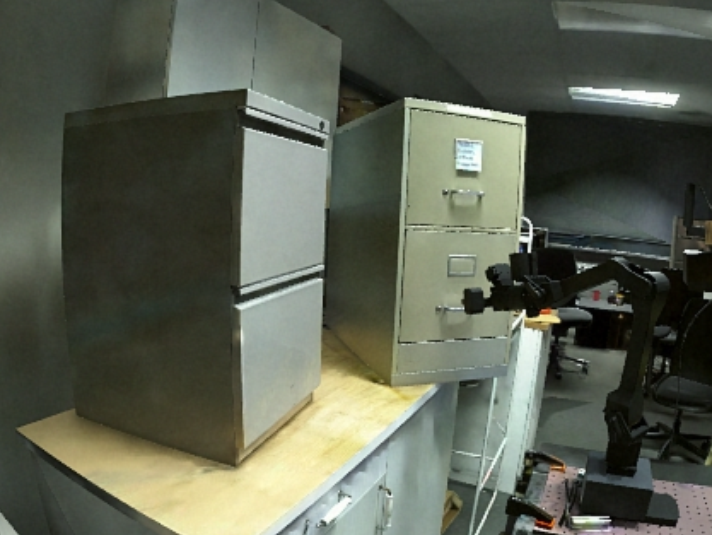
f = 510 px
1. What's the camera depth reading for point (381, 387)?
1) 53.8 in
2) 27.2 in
1
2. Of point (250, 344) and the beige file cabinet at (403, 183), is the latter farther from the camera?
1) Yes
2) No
1
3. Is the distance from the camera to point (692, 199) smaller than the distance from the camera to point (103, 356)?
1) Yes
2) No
2
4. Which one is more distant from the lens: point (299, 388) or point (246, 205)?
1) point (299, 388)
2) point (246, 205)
1
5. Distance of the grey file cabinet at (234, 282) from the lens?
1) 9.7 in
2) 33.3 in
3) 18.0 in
2
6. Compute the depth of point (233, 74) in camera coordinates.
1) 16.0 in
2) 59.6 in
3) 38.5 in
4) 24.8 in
2
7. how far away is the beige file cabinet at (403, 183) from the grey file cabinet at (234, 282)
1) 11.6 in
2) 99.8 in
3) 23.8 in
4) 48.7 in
3
